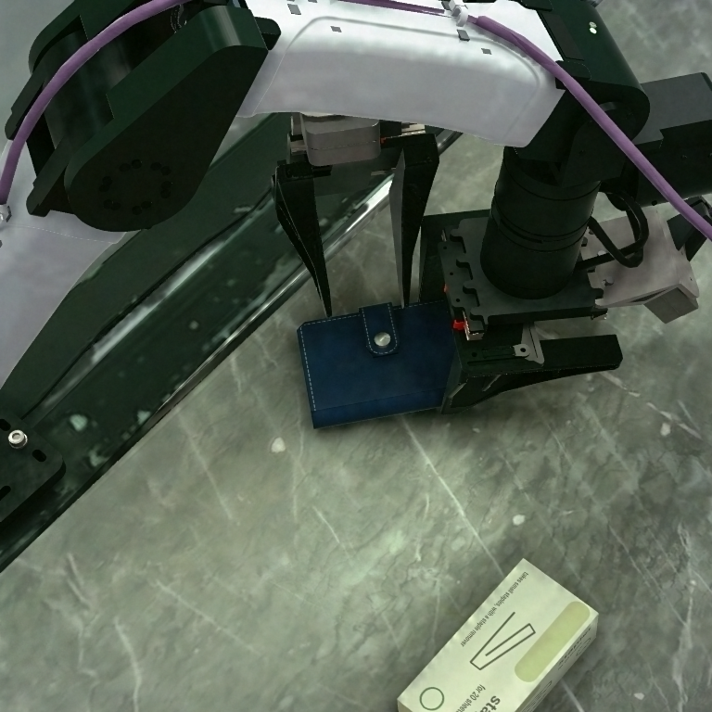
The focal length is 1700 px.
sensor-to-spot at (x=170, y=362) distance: 44.1 in.
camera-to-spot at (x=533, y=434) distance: 42.2 in.
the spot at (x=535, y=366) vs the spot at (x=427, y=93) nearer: The spot at (x=427, y=93).
